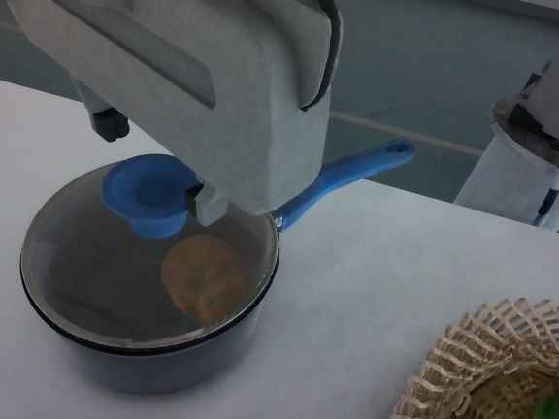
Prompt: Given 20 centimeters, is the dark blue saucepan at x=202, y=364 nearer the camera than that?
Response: no

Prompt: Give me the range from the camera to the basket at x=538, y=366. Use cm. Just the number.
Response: 34.6

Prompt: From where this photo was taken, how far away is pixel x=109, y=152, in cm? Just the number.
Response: 47.3

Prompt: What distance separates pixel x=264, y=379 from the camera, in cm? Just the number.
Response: 31.7

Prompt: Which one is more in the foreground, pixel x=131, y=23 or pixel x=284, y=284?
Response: pixel x=131, y=23

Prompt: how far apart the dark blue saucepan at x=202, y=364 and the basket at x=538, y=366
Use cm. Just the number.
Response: 28.0

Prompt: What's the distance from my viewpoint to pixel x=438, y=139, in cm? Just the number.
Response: 199.9

